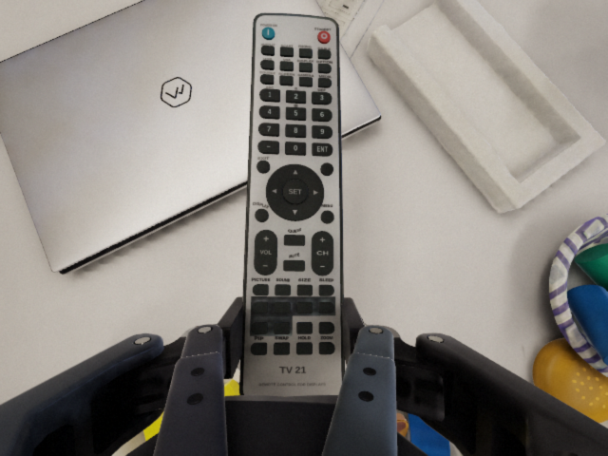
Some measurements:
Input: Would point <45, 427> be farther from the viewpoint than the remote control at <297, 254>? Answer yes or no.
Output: no
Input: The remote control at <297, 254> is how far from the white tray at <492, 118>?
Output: 27.3cm
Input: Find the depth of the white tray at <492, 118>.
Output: 27.5cm
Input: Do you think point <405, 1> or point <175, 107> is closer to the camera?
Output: point <175, 107>
